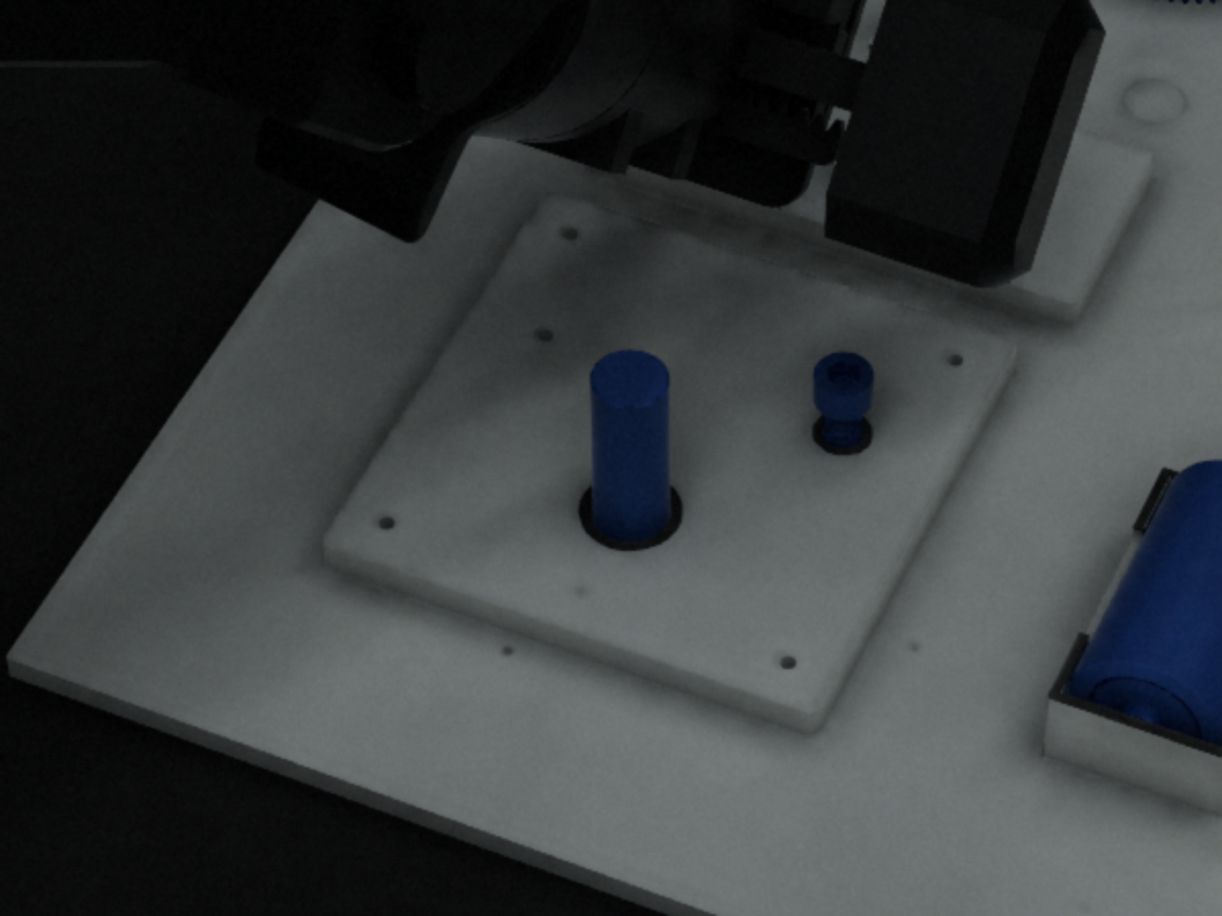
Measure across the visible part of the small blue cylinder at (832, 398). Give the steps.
True size ≈ 1.3 cm
Edges: (811, 397), (872, 402)
Size in pixels = √((872 - 811)² + (402 - 397)²) = 61 px
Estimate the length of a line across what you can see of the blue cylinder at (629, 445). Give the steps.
True size ≈ 1.6 cm
Edges: (591, 446), (668, 445)
Size in pixels = √((668 - 591)² + (446 - 445)²) = 77 px
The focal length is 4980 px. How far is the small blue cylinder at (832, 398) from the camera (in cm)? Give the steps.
Distance from the camera = focal length × true size / size in pixels = 4980 × 1.3 / 61 = 106.1 cm
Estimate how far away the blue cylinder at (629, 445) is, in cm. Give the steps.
Distance from the camera = focal length × true size / size in pixels = 4980 × 1.6 / 77 = 103.5 cm
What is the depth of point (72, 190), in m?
1.110
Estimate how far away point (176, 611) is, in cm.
102.4
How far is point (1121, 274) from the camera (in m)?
1.090
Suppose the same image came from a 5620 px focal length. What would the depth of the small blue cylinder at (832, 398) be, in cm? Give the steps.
Distance from the camera = focal length × true size / size in pixels = 5620 × 1.3 / 61 = 119.8 cm
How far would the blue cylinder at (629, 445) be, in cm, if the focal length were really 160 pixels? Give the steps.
Distance from the camera = focal length × true size / size in pixels = 160 × 1.6 / 77 = 3.3 cm
